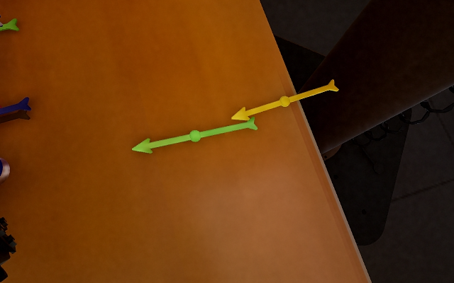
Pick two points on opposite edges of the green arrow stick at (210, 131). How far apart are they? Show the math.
Real size: about 9.7 cm
Edge pixels: (132, 149), (253, 122)
Apparent size = sqrt((253 - 132)^2 + (149 - 122)^2) = 124 px
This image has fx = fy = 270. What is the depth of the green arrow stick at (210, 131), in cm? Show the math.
Depth = focal length * real size / apparent size = 270 * 9.7 / 124 = 21.1 cm
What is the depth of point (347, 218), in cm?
66.9
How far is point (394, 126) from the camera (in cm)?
75.2
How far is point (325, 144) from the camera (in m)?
0.59
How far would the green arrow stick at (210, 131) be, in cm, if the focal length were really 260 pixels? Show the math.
Depth = focal length * real size / apparent size = 260 * 9.7 / 124 = 20.3 cm
